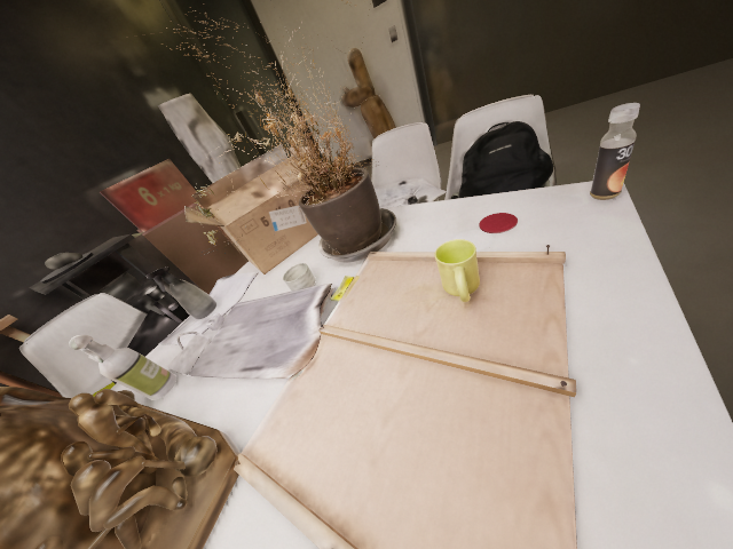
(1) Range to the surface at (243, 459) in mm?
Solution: Looks like 421 mm.
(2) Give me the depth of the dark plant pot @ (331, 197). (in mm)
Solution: It's about 717 mm away.
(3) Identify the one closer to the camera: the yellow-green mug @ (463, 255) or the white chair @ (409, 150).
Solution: The yellow-green mug is closer.
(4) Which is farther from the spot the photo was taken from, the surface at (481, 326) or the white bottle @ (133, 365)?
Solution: The white bottle @ (133, 365) is further away.
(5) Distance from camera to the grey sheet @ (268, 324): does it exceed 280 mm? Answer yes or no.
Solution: Yes
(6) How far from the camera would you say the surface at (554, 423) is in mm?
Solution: The camera is 323 mm from the surface at (554, 423).
